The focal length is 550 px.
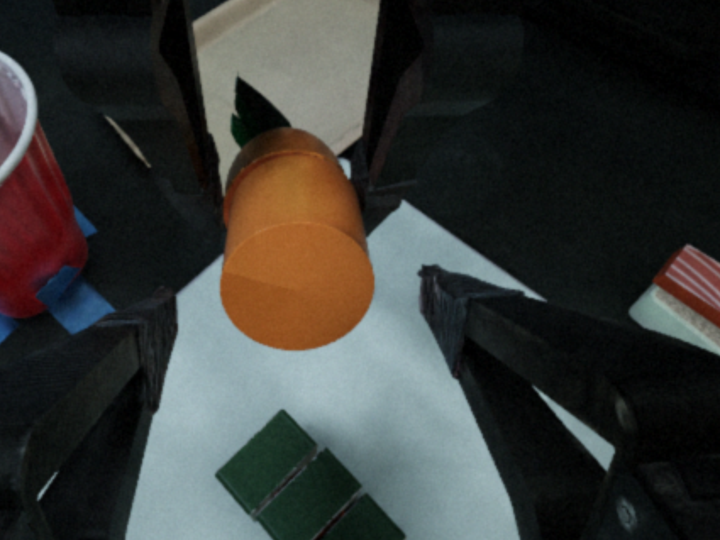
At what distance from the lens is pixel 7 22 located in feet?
1.224

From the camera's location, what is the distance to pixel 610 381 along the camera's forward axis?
0.080 meters

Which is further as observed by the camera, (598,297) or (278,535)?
(598,297)

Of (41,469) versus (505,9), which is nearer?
(41,469)

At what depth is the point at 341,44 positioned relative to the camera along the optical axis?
0.384 m

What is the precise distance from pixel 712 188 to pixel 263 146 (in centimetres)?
30.5

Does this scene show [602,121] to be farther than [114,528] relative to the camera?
Yes

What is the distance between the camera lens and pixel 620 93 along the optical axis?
0.387 metres

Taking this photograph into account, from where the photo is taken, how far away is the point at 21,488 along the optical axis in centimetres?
6.5

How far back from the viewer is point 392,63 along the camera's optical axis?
15.7cm

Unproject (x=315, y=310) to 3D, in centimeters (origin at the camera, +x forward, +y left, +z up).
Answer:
(13.3, 1.1, -1.0)

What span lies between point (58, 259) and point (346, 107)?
0.654 ft

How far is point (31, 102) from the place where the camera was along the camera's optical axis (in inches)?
7.82

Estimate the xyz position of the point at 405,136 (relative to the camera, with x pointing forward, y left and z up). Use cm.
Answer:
(14.1, -1.1, 3.4)

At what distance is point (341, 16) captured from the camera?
399mm

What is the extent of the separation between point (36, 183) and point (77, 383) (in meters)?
0.161

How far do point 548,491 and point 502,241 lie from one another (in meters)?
0.226
